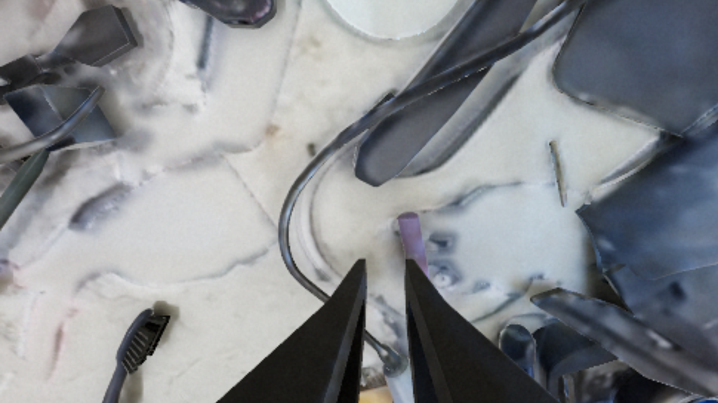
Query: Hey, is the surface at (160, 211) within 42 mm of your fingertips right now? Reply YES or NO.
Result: NO.
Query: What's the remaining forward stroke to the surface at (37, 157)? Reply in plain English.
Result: Moving straight along its axis, the tool tip reaches the level of the surface at (37, 157) after 10 mm.
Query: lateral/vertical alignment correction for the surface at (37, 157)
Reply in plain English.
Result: To point right at the surface at (37, 157), I need to shift 124 mm left and 43 mm up.
